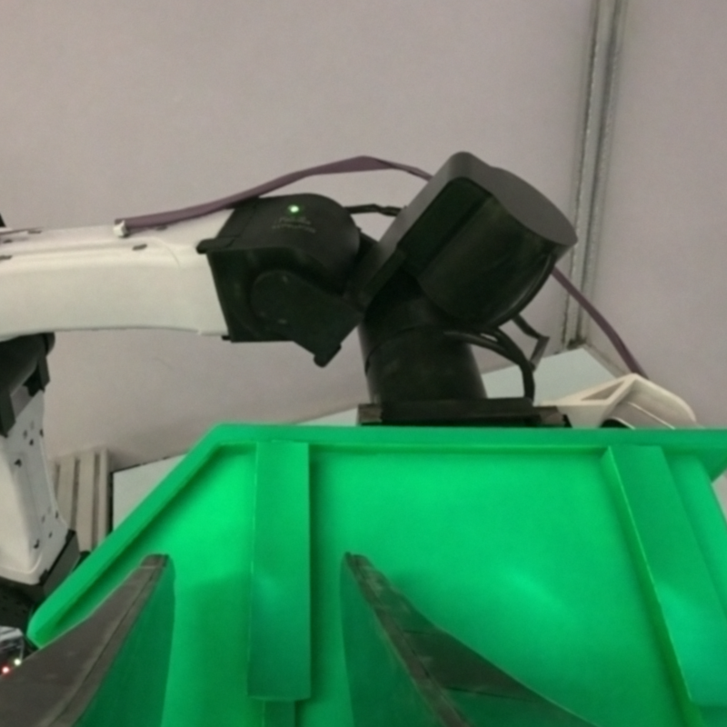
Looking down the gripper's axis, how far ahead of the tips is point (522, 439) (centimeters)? Estimated 3.9 centimeters.
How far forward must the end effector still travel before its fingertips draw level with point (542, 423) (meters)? 0.114 meters or so.
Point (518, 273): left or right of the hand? I'd say right.
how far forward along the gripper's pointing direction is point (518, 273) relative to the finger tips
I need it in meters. I'd say 0.176 meters.
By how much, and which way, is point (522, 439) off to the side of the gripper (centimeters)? Probably 6.8 centimeters right.
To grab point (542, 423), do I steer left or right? Confirmed: right.
